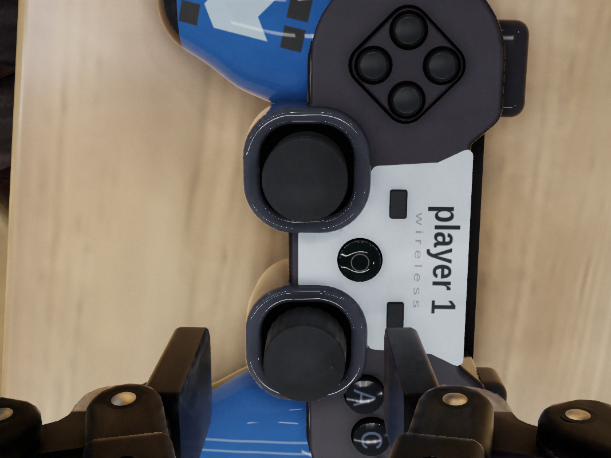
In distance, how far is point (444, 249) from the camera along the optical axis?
20.2 centimetres

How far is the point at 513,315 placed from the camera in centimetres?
24.9

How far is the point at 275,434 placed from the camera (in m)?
0.22

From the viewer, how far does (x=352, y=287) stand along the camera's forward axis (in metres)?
0.20

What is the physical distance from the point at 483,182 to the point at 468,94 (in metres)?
0.05

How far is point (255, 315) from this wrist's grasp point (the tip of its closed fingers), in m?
0.03

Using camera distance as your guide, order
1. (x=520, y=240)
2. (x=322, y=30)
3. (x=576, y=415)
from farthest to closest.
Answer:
1. (x=520, y=240)
2. (x=322, y=30)
3. (x=576, y=415)

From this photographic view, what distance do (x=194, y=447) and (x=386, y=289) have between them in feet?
0.22

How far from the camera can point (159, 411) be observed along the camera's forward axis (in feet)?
0.43

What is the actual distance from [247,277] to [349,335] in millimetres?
51

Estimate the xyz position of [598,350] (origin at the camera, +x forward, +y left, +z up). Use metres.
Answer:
(0.251, -0.088, -0.036)

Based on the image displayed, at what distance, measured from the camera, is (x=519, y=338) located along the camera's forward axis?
9.86 inches

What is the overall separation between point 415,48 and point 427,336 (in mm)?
70

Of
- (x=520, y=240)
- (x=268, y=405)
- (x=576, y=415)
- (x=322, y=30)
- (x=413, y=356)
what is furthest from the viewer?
(x=520, y=240)

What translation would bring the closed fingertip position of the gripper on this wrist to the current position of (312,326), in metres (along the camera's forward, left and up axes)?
(0.010, -0.004, 0.007)

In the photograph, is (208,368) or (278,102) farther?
(278,102)

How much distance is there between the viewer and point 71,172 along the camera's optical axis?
0.24 meters

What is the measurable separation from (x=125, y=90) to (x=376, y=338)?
9.9 cm

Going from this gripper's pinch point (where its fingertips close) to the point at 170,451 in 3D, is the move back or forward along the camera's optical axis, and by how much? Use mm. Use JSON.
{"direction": "back", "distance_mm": 73}

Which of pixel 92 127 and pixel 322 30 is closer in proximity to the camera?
pixel 322 30

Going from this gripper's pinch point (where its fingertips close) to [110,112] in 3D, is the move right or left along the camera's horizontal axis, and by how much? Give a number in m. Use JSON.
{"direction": "left", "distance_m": 0.053}

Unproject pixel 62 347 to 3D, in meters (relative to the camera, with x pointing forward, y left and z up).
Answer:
(0.255, 0.073, -0.036)

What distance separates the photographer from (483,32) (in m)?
0.19

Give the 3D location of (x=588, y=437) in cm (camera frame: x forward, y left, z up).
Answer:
(12.3, -4.2, -3.1)

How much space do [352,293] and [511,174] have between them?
0.217ft

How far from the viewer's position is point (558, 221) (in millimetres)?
242

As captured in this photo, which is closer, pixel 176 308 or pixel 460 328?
pixel 460 328
